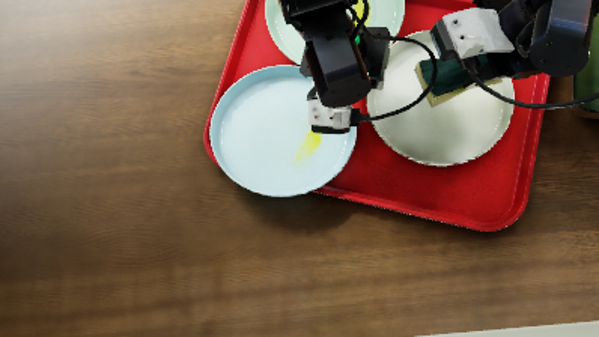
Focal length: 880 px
Q: Give me the range from the camera to point <202, 270>. Answer in m. Answer in JSON.
A: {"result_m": 1.093}
Q: Measure how far point <92, 154> and point <29, 334> are from each other. Answer in m. Answer in JSON.
A: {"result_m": 0.237}
Q: Judging from the image, how far is point <516, 185> from point <395, 56>? Answer in m. Answer in JSON.
A: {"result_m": 0.226}
Q: Determine the distance from point <202, 270> to point <228, 130>. Answer in m. Answer in JSON.
A: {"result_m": 0.179}
Q: How far does point <92, 154> lie from the point of view of this shot? Answer in m. Answer in JSON.
A: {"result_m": 1.151}
